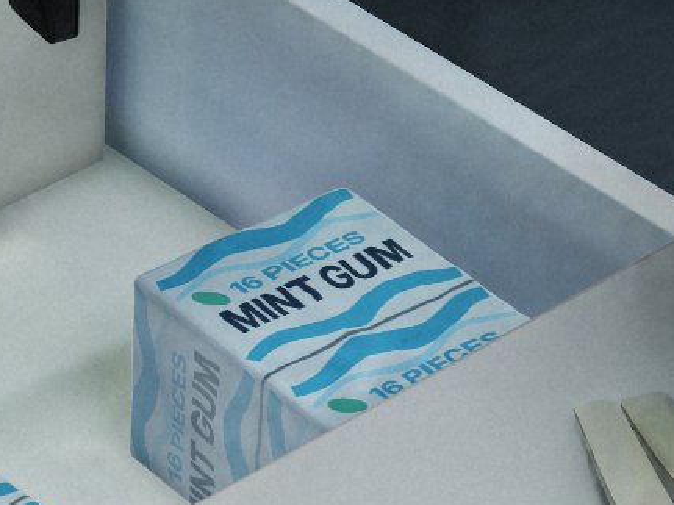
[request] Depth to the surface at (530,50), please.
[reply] 2.63 meters or so.
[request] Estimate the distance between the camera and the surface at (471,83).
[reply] 1.14 meters, roughly.
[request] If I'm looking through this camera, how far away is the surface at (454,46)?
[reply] Approximately 2.63 meters.
